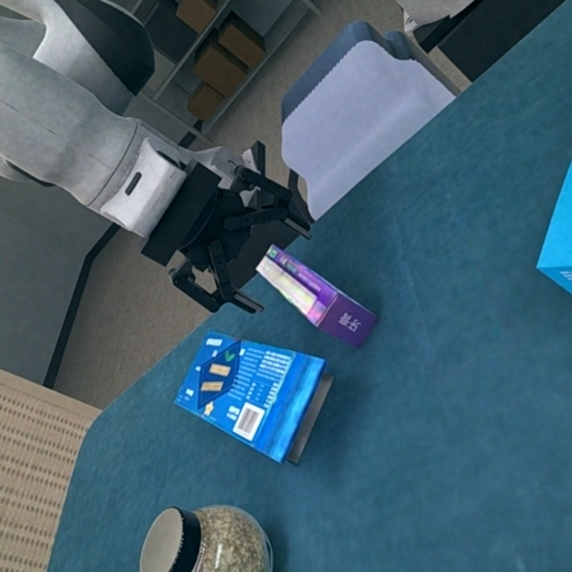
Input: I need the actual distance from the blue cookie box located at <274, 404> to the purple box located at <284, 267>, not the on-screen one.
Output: 0.174 meters
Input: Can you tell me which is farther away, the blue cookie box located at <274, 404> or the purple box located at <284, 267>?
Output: the purple box
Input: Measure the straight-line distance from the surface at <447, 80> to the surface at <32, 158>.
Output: 0.802 meters
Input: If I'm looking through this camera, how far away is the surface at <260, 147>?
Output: 1.060 meters
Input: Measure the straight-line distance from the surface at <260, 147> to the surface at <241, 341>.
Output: 0.508 meters
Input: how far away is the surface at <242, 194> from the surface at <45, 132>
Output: 0.499 meters
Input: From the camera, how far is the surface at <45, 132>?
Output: 0.468 meters
